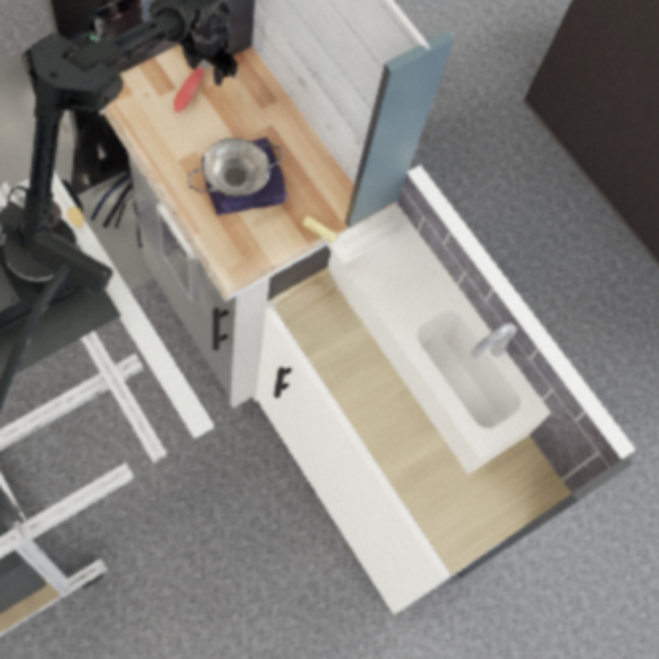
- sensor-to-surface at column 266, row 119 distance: 5.3ft
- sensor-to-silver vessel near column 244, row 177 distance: 5.2ft
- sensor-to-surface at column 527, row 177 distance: 7.6ft
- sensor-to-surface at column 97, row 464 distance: 6.7ft
